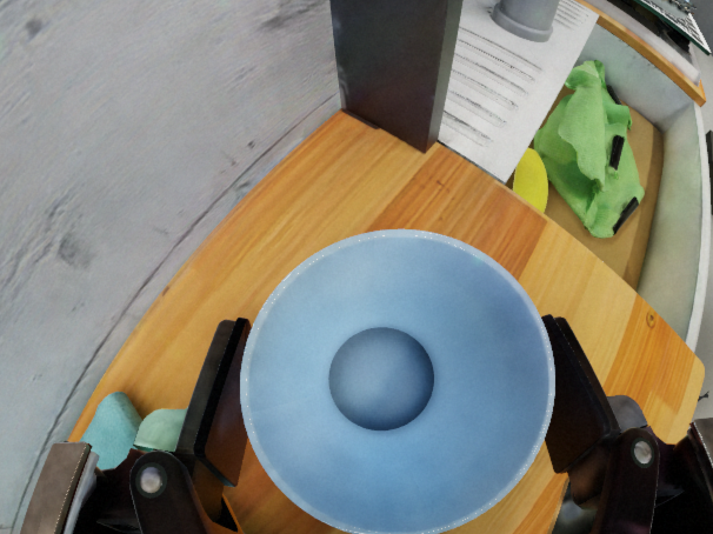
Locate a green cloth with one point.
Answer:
(580, 152)

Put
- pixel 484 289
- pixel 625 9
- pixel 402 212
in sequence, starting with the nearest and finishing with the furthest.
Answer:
pixel 484 289 → pixel 402 212 → pixel 625 9

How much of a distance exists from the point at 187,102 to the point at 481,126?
0.429ft

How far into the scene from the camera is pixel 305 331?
0.065 m

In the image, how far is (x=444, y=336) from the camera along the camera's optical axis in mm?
84

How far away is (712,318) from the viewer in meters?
0.631

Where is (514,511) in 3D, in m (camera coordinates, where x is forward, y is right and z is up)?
(0.088, 0.059, -0.092)

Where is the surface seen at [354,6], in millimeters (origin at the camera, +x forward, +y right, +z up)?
(88, -1, 91)

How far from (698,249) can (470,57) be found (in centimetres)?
20.6

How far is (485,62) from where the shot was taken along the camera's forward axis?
0.161 metres

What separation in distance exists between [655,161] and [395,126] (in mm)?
329

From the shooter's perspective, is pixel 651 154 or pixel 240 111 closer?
pixel 240 111

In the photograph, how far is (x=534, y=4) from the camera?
147 millimetres

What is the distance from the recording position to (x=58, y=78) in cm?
4.2

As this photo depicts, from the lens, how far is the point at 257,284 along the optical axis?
0.119 m

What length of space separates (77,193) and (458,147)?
148mm

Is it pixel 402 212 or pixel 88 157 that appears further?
pixel 402 212

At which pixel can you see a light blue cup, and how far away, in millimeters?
[414,327], 97 millimeters

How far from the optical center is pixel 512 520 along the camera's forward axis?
87mm
